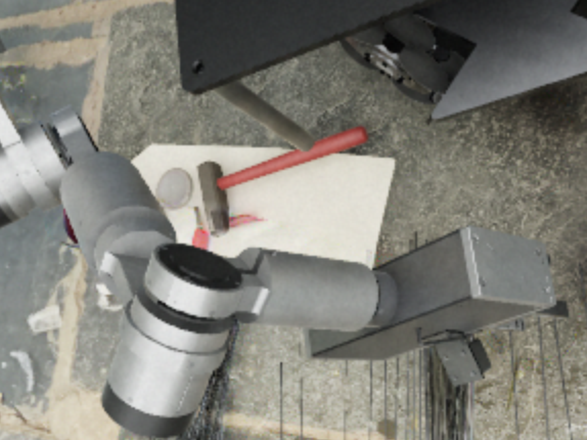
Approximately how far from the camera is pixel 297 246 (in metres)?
0.94

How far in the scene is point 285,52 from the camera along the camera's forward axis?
0.59 m

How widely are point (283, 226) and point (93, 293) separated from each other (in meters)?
0.33

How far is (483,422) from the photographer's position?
0.77 metres

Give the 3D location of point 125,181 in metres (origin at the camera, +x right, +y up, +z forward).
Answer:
(-0.111, 0.024, 0.507)

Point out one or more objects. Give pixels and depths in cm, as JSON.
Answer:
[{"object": "red handled hammer", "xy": [215, 222], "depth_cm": 97.9}]

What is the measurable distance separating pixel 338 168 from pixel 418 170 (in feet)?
0.34

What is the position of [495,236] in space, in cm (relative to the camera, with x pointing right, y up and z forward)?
(12.1, -1.0, 44.1)

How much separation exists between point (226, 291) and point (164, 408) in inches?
2.96

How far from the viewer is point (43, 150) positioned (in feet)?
1.95

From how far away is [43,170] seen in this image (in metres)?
0.59

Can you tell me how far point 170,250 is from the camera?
1.301 ft

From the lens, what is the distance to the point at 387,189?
2.934 feet

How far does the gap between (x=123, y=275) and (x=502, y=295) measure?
0.22 meters

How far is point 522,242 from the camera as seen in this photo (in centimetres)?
45.6
